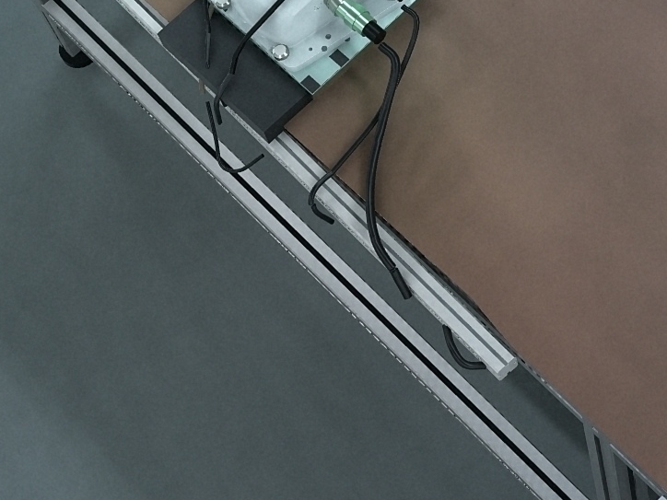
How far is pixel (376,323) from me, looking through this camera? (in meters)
2.67
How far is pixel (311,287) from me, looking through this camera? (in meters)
2.90
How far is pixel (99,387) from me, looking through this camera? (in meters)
2.90
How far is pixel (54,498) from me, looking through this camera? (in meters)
2.84
